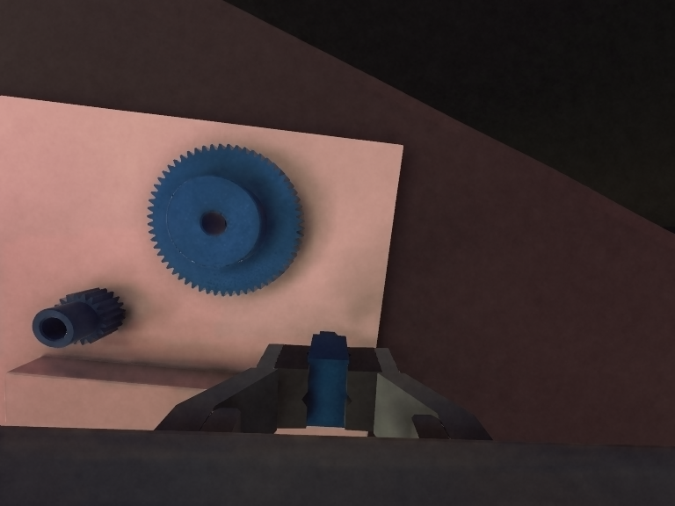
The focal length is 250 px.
How far from the camera would you say the small blue toothed cylinder located at x=68, y=327 is in mm? 94
How far is the spot at x=625, y=376 from me, looking through this camera in mm? 130
Depth reading at the spot at x=132, y=296 in mm? 114
From where the camera sits, does the spot at x=352, y=401 lie nearer than the spot at x=232, y=106? Reply YES or NO. YES
depth of the spot at x=137, y=263
In mm, please. 112
Looking at this photo, what's the depth of the spot at x=50, y=237 in mm? 110
From the camera, how far is the spot at x=275, y=348 in mm? 79
